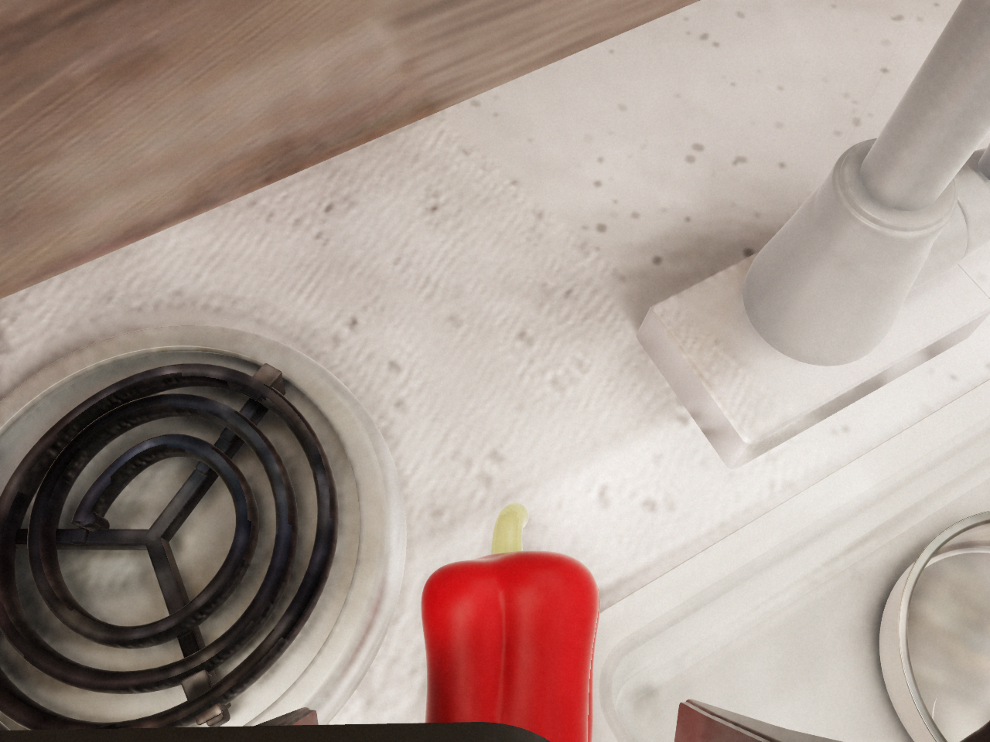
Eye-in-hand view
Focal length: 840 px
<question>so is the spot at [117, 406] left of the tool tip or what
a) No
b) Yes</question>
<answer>b</answer>
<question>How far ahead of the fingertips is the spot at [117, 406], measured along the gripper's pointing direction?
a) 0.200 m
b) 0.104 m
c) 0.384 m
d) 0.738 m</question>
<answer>b</answer>
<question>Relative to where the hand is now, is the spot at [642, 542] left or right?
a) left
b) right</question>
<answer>b</answer>
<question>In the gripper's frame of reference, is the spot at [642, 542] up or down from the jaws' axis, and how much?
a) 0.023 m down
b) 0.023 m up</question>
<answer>a</answer>
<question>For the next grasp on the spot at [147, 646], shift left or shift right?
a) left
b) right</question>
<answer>a</answer>
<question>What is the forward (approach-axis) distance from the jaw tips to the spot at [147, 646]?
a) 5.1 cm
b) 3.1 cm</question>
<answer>a</answer>
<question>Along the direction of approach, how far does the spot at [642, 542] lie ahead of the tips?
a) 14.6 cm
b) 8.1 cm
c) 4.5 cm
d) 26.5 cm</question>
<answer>b</answer>
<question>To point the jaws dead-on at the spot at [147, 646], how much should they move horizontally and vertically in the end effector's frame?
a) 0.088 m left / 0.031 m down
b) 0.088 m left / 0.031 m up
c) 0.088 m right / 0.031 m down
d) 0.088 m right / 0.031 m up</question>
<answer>a</answer>
